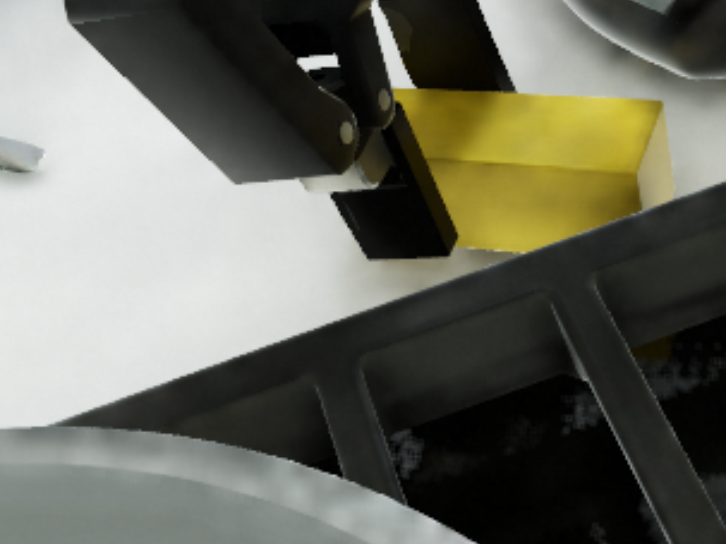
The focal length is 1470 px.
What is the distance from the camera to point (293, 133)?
27.8 cm

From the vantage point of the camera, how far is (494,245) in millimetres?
359

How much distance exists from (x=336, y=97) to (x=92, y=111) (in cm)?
17.8

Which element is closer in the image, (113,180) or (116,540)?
(116,540)

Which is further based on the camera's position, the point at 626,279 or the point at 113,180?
the point at 113,180

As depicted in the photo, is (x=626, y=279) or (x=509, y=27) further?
(x=509, y=27)

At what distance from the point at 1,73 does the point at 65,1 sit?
0.226 meters

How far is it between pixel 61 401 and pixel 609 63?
0.565 feet

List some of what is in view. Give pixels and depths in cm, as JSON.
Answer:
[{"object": "grate", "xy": [691, 243], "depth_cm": 29.7}, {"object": "metal utensil", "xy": [22, 161], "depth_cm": 43.3}]

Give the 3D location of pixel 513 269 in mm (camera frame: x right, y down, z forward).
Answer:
(31, -1, 302)

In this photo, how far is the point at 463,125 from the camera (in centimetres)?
35.2

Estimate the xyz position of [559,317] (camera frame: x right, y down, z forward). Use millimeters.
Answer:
(39, 9, 291)

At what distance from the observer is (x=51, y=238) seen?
41.0 centimetres

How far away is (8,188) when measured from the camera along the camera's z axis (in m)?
0.433

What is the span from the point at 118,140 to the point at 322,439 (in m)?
0.166

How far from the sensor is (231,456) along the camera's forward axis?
151 millimetres

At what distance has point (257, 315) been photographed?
14.45 inches

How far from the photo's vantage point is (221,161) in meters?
0.295
